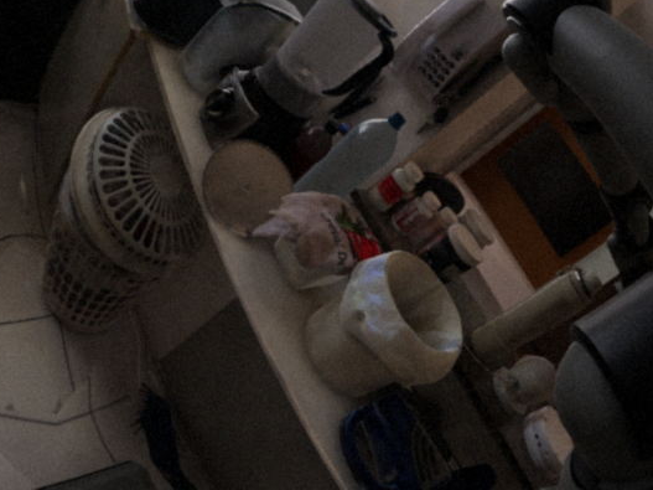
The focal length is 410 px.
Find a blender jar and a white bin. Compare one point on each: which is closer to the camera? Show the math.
Blender jar: pixel (353, 25), depth ≈ 68.0 cm
White bin: pixel (373, 344), depth ≈ 54.4 cm
Depths: 54.4 < 68.0
Closer to the camera: white bin
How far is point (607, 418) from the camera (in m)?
0.154
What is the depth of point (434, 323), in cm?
68.6
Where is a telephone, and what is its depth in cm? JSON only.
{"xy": [407, 53], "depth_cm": 75.4}
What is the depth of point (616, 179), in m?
0.419
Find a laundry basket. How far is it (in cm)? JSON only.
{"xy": [87, 280], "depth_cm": 87.6}
